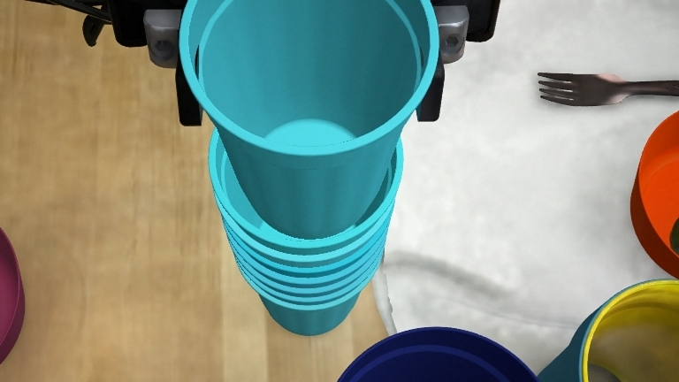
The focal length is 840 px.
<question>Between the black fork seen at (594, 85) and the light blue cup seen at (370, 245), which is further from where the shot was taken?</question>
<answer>The black fork.</answer>
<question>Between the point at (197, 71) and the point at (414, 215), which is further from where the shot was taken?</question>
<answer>The point at (414, 215).</answer>
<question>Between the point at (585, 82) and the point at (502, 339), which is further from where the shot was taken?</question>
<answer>The point at (585, 82).</answer>
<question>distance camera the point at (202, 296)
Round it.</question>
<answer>52 cm.</answer>
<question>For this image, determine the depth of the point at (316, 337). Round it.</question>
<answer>51 cm.</answer>
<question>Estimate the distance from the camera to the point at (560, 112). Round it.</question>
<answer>57 cm.</answer>
